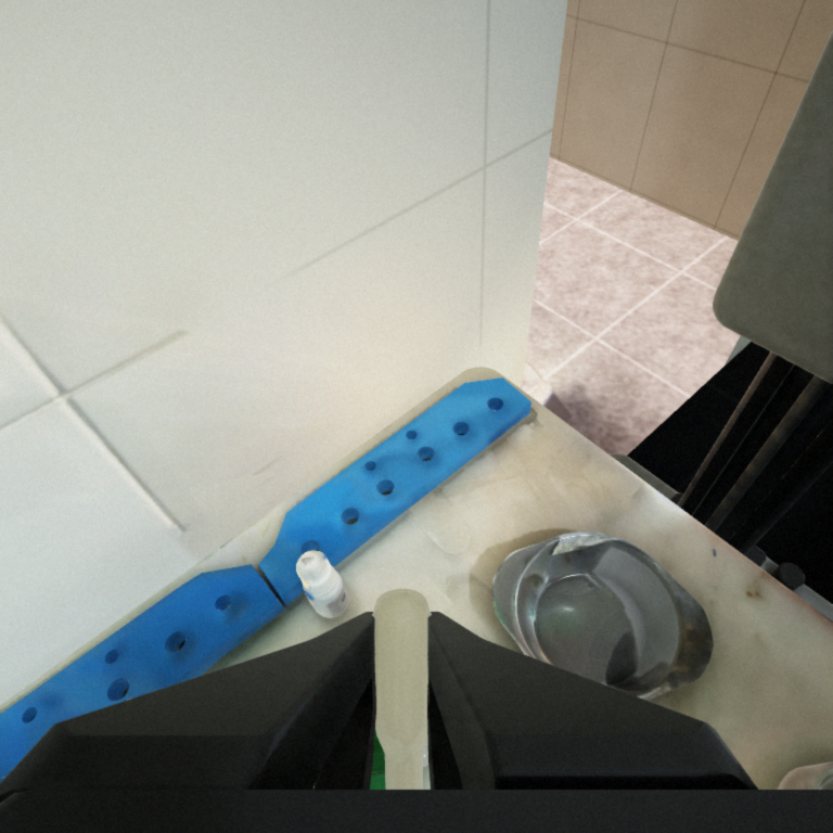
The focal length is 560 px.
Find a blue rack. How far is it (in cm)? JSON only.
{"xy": [344, 494], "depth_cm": 36.9}
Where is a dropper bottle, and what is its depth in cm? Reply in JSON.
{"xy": [330, 600], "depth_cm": 31.3}
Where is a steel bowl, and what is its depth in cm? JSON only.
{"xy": [594, 600], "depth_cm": 32.9}
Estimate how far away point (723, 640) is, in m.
0.312
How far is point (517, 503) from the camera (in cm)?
37.2
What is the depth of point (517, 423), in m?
0.412
